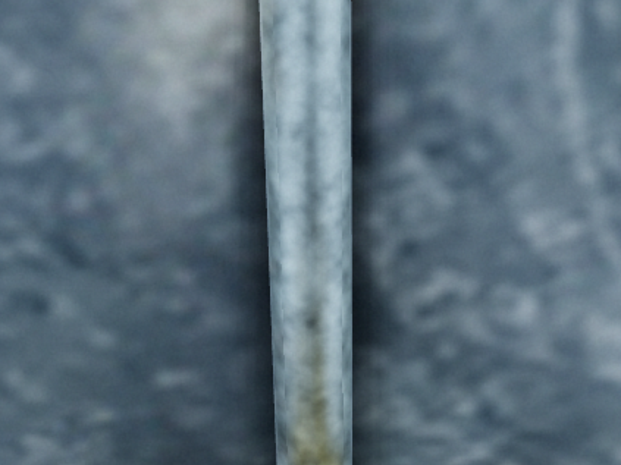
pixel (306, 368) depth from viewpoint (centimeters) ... 7
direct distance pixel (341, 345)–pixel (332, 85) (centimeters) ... 2
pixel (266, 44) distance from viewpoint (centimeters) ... 6
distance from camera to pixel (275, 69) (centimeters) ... 6
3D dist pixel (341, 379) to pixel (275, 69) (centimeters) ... 3
